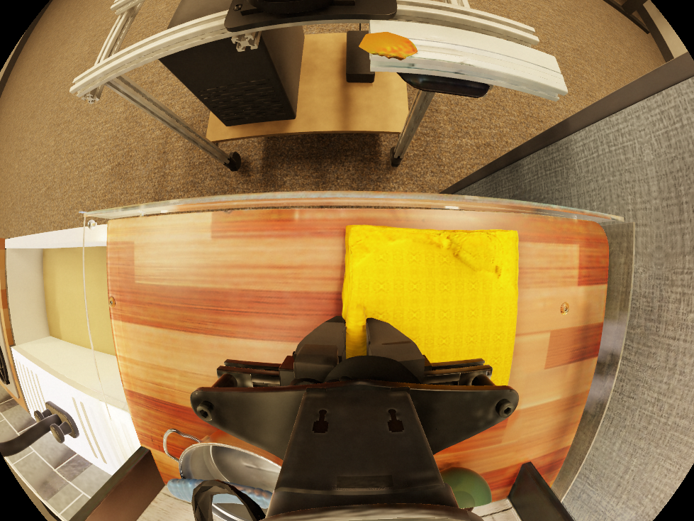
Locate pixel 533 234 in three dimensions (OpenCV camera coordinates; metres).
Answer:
(0.118, -0.017, 0.146)

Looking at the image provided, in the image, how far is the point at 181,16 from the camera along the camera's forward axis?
9.21 inches

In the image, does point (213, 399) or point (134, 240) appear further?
point (134, 240)

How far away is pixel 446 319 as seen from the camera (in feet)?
0.464

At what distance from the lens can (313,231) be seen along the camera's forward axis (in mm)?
149

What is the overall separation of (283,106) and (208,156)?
14.46 inches

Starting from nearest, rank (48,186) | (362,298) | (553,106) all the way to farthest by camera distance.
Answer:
(362,298)
(553,106)
(48,186)

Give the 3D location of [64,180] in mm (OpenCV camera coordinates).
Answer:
(-1226, -347, 697)

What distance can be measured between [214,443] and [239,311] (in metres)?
0.081

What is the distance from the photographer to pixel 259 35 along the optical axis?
183 millimetres

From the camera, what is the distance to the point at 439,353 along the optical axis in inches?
5.58

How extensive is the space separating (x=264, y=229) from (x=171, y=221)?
67 millimetres

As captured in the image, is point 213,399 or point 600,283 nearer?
point 213,399

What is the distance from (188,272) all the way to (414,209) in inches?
5.56

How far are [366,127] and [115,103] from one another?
3.420ft

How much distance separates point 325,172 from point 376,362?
0.649 m

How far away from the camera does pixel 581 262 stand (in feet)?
0.477

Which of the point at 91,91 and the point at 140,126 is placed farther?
the point at 140,126

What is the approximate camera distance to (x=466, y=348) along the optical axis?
5.59 inches

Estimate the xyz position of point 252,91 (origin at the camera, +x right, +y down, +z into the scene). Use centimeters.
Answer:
(-15.8, -28.1, 38.0)

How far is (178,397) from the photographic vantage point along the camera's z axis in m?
0.154

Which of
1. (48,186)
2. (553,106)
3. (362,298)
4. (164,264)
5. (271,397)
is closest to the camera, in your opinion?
(271,397)

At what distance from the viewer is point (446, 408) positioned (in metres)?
0.066
